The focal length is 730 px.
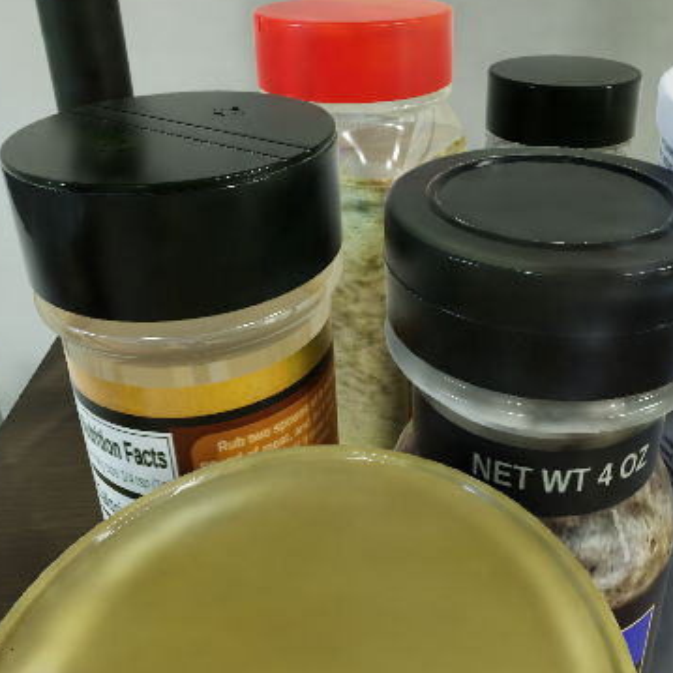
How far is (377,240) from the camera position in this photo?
195 millimetres

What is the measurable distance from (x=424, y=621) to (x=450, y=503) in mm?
18

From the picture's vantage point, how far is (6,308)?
1.660ft

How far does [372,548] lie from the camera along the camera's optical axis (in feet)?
0.32

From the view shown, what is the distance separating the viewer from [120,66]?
275 mm

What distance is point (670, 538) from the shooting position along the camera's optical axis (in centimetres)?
12.7

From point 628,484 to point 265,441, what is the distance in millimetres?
61

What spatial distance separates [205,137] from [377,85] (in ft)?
0.24

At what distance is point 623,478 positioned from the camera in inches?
4.52

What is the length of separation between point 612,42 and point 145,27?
274 millimetres

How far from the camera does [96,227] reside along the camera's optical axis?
0.10 m

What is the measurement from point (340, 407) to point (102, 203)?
0.456 feet

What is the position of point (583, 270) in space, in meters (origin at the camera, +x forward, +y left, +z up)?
(0.089, -0.031, 0.009)

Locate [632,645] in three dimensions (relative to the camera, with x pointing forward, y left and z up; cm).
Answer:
(13.0, -5.1, -5.2)

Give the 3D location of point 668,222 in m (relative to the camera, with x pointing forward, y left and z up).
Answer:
(0.099, -0.047, 0.016)

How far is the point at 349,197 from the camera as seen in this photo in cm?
19.1

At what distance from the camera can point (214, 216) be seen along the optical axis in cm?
10.6
